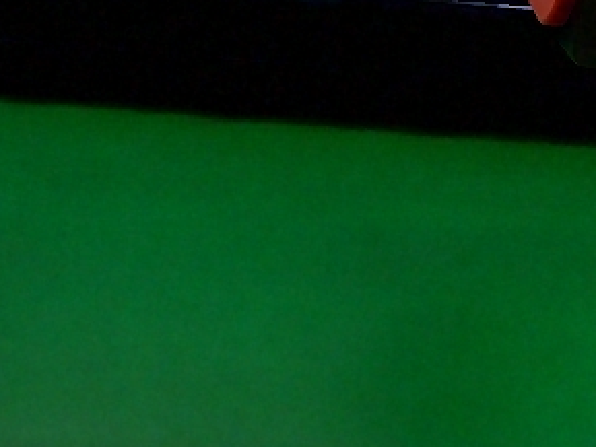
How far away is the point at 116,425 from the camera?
15.4cm

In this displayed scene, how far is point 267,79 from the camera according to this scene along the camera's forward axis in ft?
0.733

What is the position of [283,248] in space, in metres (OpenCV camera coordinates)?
(-0.003, 0.004, 0.187)

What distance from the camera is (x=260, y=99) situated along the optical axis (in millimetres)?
218

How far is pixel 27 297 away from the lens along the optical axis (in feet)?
0.560

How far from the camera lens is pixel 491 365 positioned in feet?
0.565

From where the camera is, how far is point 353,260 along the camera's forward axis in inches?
7.34

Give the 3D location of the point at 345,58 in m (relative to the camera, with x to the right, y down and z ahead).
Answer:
(0.009, -0.032, 0.211)

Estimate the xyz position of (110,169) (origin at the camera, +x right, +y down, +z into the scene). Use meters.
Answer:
(-0.035, -0.010, 0.197)

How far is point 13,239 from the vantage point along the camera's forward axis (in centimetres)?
18.0

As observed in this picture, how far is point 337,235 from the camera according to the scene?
191 mm

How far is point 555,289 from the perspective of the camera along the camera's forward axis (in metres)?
0.187

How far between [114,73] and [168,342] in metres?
0.074
